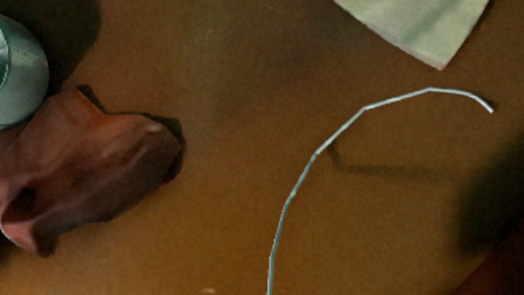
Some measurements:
From this photo, how wide is the reddish-brown cloth at pixel 93,150? Tell me briefly.
Answer:
The reddish-brown cloth at pixel 93,150 measures 88 mm across.
What is the distance between the camera and the reddish-brown cloth at pixel 93,150? Tell me briefly.
Answer:
Looking through the camera, the reddish-brown cloth at pixel 93,150 is about 271 mm away.
